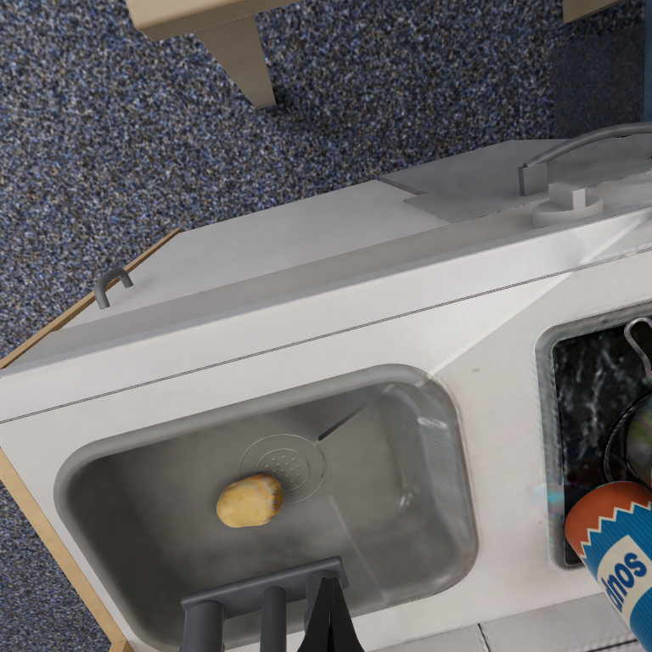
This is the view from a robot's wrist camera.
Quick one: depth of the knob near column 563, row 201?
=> Roughly 25.3 centimeters.
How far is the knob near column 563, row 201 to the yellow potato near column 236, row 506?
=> Roughly 28.4 centimeters.
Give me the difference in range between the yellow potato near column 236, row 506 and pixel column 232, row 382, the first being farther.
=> Roughly 6.6 centimeters.
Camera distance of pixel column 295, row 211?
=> Roughly 58.3 centimeters.
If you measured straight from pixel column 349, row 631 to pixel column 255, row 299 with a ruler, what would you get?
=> Roughly 18.3 centimeters.
